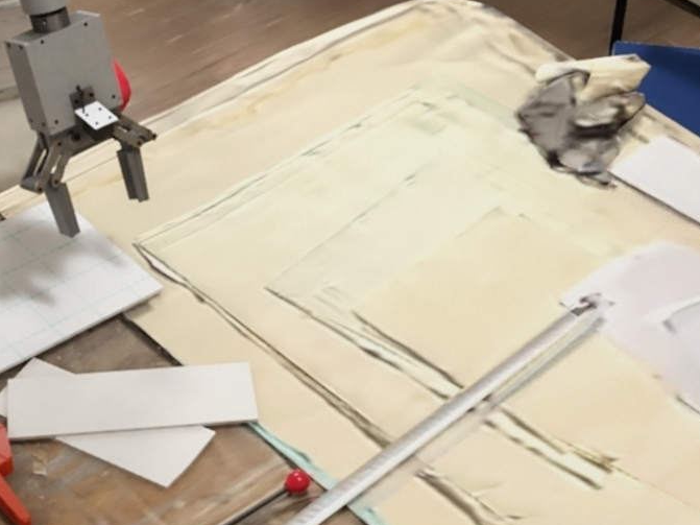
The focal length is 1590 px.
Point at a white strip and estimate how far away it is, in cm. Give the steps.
Pixel: (187, 397)
Endpoints: (8, 410), (253, 391)
Size in pixels = sqrt((253 - 8)^2 + (410 - 391)^2) = 246 px
Actual size: about 24.6 cm
Depth = focal length * actual size / size in pixels = 1590 * 24.6 / 246 = 159.0 cm
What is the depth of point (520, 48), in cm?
210.6
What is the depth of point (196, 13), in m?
3.406
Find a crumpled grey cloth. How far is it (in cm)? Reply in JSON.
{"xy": [575, 124], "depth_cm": 196.9}
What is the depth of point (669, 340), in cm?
172.0
